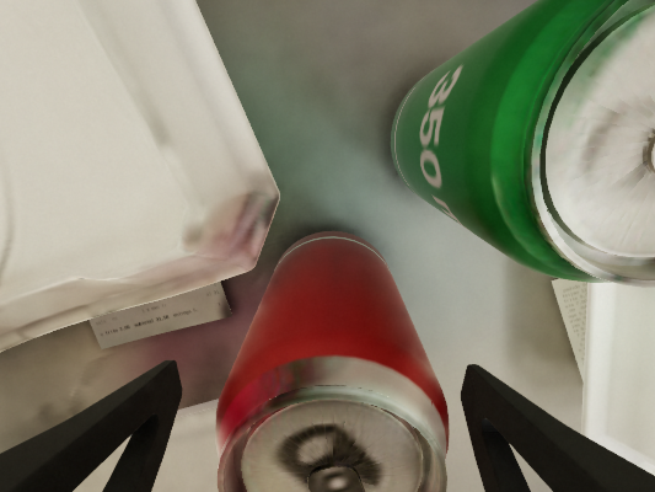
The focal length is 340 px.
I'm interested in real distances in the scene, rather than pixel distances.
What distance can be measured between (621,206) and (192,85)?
0.117m

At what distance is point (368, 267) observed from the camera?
0.454 ft

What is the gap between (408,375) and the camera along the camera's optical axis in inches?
3.30

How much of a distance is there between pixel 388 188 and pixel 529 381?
155mm

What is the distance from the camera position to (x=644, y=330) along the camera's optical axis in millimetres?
141

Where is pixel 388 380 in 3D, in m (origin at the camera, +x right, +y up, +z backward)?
(0.014, -0.031, -0.080)

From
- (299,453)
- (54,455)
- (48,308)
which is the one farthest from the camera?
(48,308)

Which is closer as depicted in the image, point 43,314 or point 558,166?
point 558,166

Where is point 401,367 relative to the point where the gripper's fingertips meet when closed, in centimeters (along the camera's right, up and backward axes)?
(2.0, 1.1, 2.3)

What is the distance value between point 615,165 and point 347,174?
127mm

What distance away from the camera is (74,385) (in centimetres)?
22.3

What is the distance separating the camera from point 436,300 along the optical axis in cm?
20.1

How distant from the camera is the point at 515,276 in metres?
0.196

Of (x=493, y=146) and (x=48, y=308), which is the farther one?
(x=48, y=308)

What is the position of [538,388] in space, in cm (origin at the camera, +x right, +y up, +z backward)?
(13.5, -9.1, -21.9)

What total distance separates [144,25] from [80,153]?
0.041m

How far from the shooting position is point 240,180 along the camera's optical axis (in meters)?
0.122

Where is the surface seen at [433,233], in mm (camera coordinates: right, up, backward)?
(58, 7, -189)

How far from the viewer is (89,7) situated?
0.088 metres

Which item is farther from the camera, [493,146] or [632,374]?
[632,374]

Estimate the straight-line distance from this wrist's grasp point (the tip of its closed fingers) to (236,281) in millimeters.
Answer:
107

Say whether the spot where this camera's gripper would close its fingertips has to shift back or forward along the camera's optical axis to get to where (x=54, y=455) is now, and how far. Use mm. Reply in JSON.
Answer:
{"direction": "back", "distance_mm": 46}

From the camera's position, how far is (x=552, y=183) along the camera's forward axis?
0.209 ft

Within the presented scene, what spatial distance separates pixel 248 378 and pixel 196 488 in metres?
0.105

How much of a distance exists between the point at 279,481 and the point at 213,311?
12.9 centimetres

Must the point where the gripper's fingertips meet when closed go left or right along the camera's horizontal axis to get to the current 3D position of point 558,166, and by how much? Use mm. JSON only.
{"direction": "right", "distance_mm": 44}

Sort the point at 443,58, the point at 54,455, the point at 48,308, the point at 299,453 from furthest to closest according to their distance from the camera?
the point at 443,58 → the point at 48,308 → the point at 299,453 → the point at 54,455
